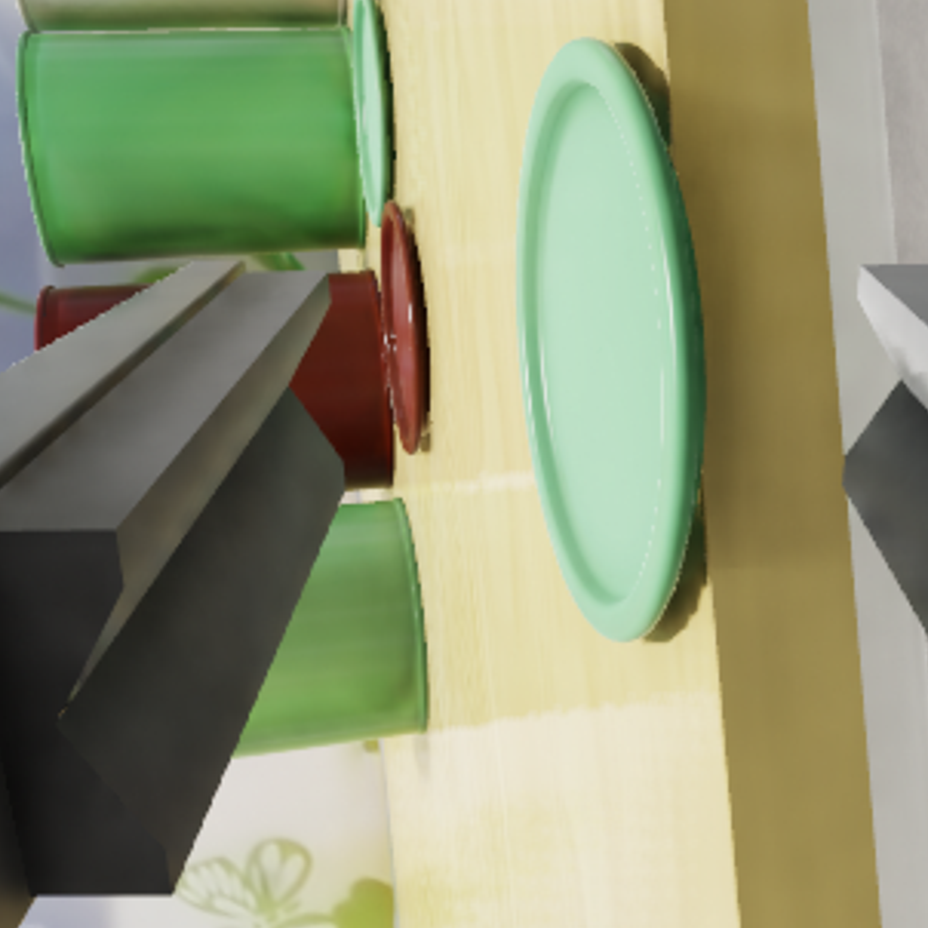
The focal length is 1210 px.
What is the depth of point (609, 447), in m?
0.182
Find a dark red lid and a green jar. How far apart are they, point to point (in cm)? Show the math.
Dark red lid: pixel (416, 407), depth ≈ 39.0 cm
Green jar: pixel (198, 130), depth ≈ 51.2 cm
Difference across the image ≈ 16.1 cm
Depth difference = 51.2 - 39.0 = 12.2 cm
Distance = √(difference across the image² + depth difference²) = √(16.1² + 12.2²) = 20.2 cm
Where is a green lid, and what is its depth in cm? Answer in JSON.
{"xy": [603, 456], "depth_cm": 18.6}
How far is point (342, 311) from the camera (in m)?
0.515
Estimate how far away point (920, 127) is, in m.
1.456
